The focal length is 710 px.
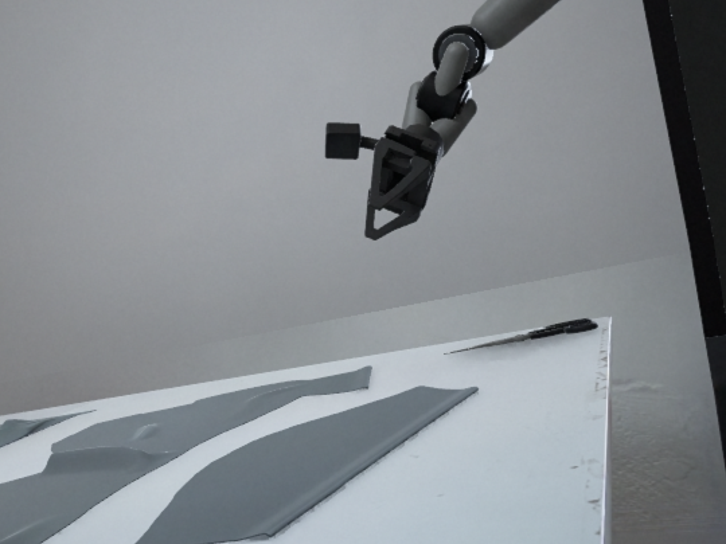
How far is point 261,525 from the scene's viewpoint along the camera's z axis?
0.437m

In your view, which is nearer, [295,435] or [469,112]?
[295,435]

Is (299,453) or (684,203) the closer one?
(299,453)

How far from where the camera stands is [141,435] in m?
0.838

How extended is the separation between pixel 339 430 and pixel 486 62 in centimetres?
48.0

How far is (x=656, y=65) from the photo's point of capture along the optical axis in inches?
58.50

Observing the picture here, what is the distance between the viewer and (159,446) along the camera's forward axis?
762mm

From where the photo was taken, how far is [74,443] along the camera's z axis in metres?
0.896

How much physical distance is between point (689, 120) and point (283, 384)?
0.997 m

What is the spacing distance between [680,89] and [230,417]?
114.1 cm

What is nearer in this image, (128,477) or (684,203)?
(128,477)

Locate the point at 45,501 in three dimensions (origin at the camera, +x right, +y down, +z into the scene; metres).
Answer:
(-0.292, 0.211, 0.616)

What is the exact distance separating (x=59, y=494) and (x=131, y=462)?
77mm

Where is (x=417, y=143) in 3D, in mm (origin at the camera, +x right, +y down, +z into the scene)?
(60, -145, 814)

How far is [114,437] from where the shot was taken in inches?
34.75

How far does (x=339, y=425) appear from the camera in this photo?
68.5 centimetres

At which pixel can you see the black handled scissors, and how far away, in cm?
[586,325], 93.5 cm

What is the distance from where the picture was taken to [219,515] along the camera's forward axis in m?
0.478
